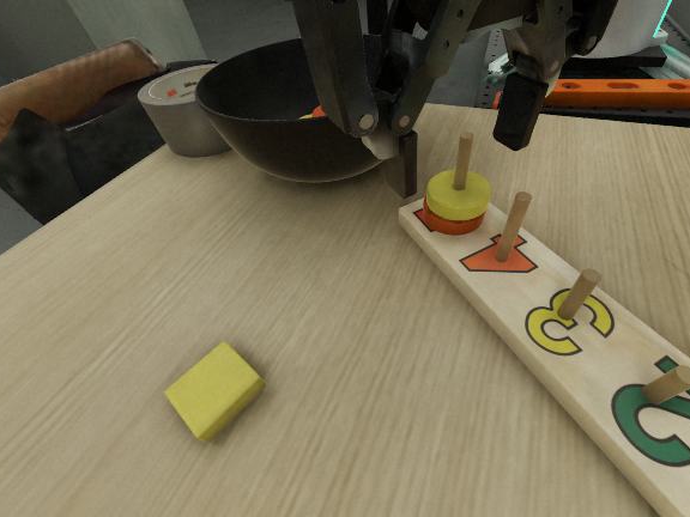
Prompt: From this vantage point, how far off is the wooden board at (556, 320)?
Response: Roughly 13.7 cm from the viewpoint.

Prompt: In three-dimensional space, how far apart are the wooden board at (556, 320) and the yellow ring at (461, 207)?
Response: About 7.1 cm.

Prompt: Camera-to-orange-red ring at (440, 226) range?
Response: Maybe 17.9 cm.

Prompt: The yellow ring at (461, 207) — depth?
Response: Roughly 16.5 cm.

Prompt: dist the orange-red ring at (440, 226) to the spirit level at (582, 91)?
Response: Close to 33.5 cm.

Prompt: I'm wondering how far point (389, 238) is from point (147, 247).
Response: roughly 16.7 cm

